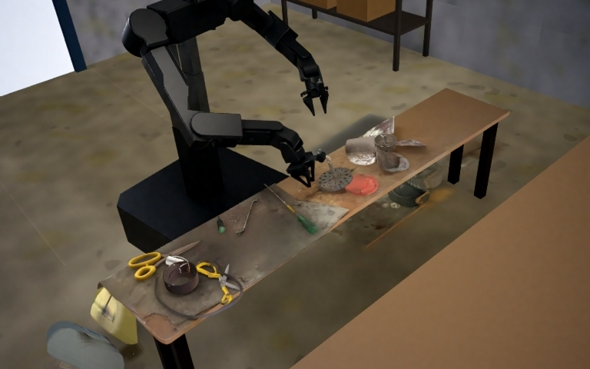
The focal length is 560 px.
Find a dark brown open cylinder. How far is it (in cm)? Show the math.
Location: (170, 278)
Edge pixels: (163, 282), (198, 273)
Span in pixels = sqrt((198 - 163)**2 + (282 - 273)**2) = 36 px
Physical span ~ 11.6 cm
Distance from the camera = focal length * physical span / span in pixels = 560 * 11.6 / 36 = 180.4 cm
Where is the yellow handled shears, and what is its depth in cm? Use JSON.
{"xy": [151, 267], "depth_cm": 178.9}
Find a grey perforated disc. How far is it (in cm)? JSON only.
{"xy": [340, 175], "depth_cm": 209.9}
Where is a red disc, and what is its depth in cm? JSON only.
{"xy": [362, 185], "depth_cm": 209.2}
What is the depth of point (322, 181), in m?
2.103
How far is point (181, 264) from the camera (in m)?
1.770
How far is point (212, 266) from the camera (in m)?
1.781
